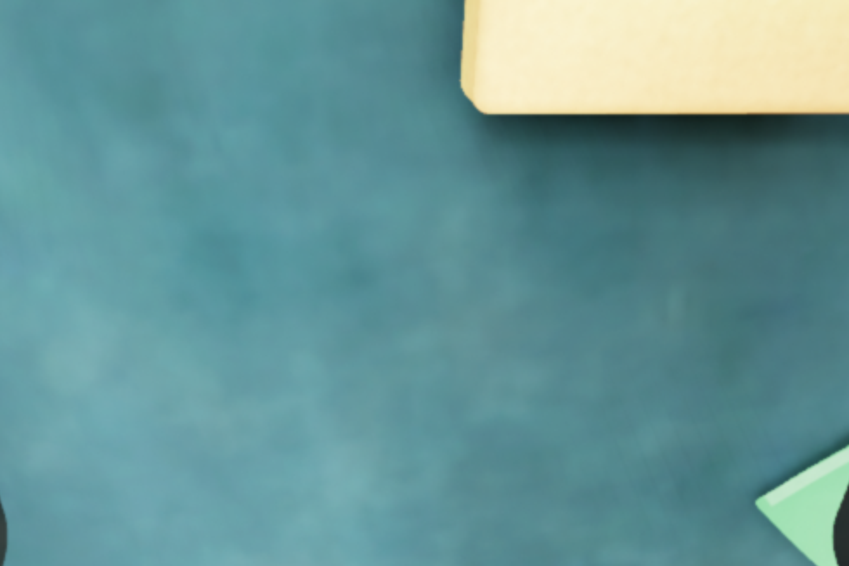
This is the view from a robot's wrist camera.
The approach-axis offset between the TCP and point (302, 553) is 6.4 cm.
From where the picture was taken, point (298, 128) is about 12.3 cm away.
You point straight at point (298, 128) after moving 1.7 cm left and 1.9 cm up.
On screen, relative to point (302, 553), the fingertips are higher.
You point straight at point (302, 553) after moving 2.1 cm left and 7.6 cm down.
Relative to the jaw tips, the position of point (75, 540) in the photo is lower.
